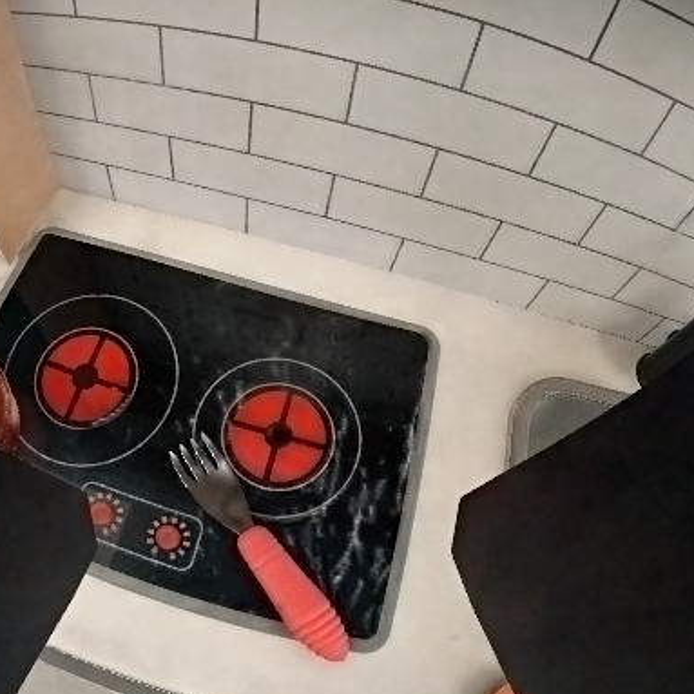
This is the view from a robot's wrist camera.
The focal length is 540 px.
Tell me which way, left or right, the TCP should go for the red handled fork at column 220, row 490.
left
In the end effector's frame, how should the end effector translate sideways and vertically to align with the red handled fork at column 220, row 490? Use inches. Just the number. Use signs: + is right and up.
[-1.4, -3.9]
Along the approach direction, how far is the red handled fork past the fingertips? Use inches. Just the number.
6.5
